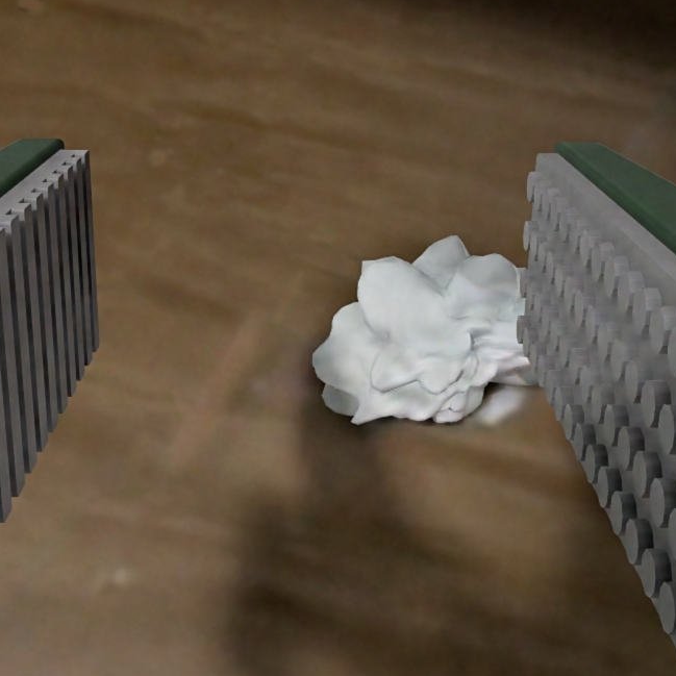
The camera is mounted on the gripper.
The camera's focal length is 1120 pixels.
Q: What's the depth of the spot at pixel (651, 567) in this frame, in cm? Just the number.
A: 7.4
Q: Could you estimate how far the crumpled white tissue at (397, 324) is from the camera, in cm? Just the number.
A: 22.6
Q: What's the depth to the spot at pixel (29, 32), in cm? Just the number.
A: 26.8
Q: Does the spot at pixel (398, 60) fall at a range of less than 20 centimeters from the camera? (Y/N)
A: N
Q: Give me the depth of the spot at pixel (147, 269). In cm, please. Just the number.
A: 24.8
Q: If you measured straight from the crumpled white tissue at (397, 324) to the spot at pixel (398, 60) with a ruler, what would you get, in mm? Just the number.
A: 77
